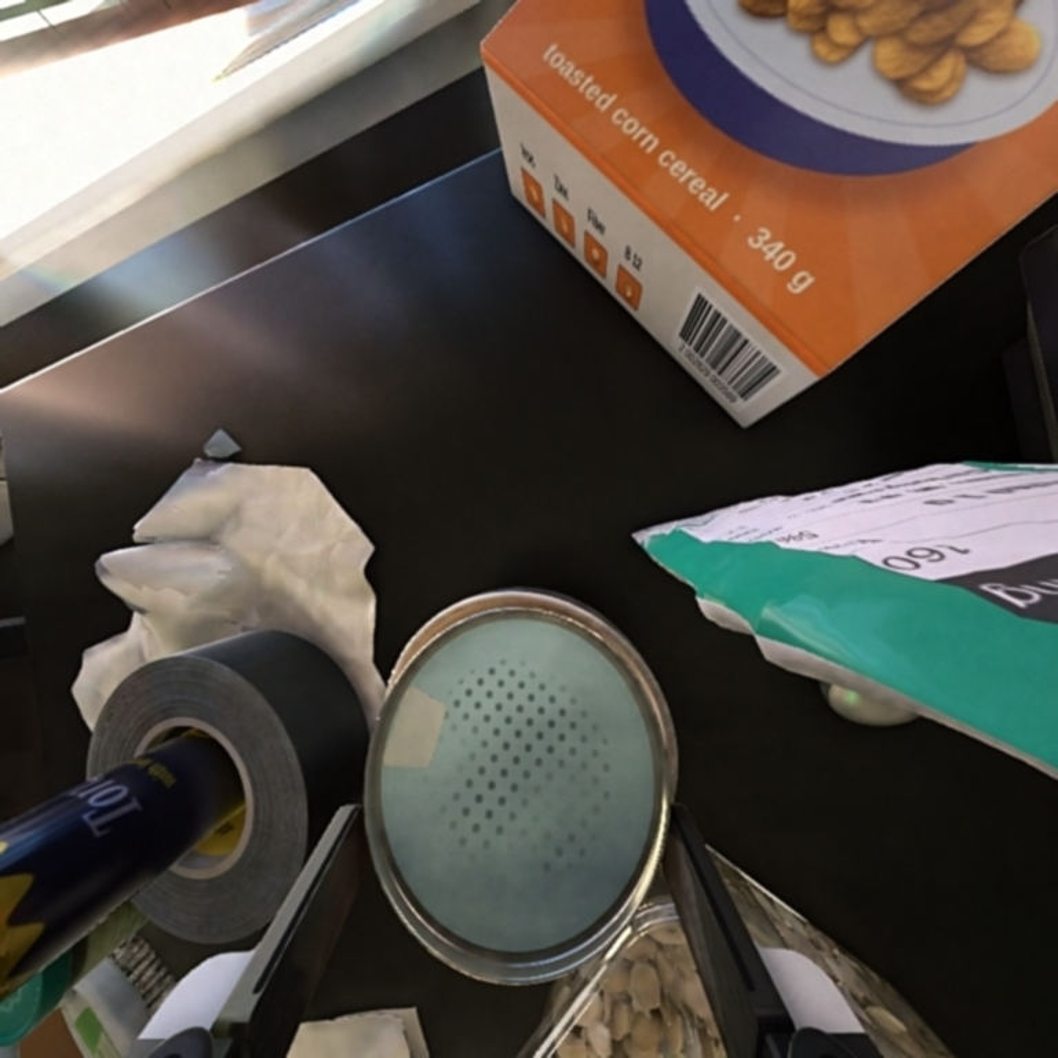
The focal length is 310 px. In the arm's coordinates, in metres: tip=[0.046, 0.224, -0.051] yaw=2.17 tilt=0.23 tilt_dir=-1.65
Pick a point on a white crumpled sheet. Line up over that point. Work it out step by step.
White crumpled sheet: pixel (283, 521)
Where the gripper would land: (533, 722)
Offset right in the image ~ -0.188 m
Offset up in the image ~ 0.094 m
Image right, in the arm's axes = (cos(yaw), sin(yaw)) = (cos(2.17), sin(2.17)) = (-0.564, 0.826)
Image up, in the arm's axes = (-sin(yaw), cos(yaw)) = (-0.826, -0.564)
Move = offset right * image right + offset up * image up = -0.188 * (-0.564, 0.826) + 0.094 * (-0.826, -0.564) = (0.028, -0.208) m
New position = tip + move = (0.046, 0.224) + (0.028, -0.208) = (0.074, 0.016) m
Length of the move = sqrt(0.028**2 + (-0.208)**2) = 0.210 m
Already lined up (within 0.02 m)? 0.210 >= 0.02, so no
